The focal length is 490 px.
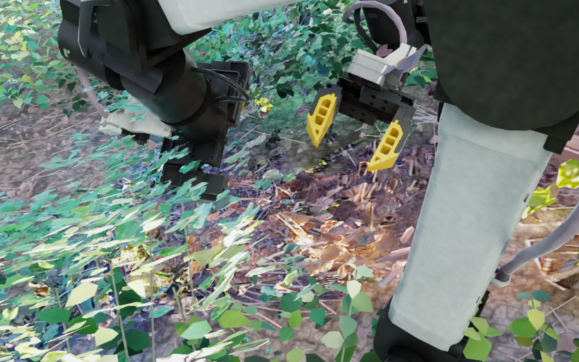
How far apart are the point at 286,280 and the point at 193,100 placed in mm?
180

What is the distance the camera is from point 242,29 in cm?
81.5

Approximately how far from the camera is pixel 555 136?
224 millimetres

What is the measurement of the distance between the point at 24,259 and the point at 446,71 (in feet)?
1.054

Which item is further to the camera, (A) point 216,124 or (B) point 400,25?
(B) point 400,25

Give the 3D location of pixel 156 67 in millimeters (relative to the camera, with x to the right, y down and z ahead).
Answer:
(-103, -87, 378)

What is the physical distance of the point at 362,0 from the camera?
0.618 m

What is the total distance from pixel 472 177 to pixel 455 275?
0.081m

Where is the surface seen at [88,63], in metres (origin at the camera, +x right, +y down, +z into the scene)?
(-0.170, -0.099, 0.412)

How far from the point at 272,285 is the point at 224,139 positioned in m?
0.229

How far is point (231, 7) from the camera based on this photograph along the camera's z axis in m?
0.297

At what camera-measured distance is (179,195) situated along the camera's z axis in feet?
1.294

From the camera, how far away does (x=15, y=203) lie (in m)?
0.451

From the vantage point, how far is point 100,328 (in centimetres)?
31.3

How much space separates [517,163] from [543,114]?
0.042 m

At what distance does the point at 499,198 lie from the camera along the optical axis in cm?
26.6

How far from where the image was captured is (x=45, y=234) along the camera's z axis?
0.435 metres

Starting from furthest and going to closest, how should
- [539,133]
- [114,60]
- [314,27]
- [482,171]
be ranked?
[314,27] > [114,60] > [482,171] > [539,133]

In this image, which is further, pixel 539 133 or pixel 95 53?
pixel 95 53

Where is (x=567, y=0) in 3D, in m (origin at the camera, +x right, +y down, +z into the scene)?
(0.097, -0.063, 0.180)

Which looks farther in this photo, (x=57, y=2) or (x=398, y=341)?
(x=57, y=2)

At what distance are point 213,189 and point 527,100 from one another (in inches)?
13.26

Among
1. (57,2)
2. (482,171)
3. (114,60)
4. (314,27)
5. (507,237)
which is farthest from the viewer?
(314,27)
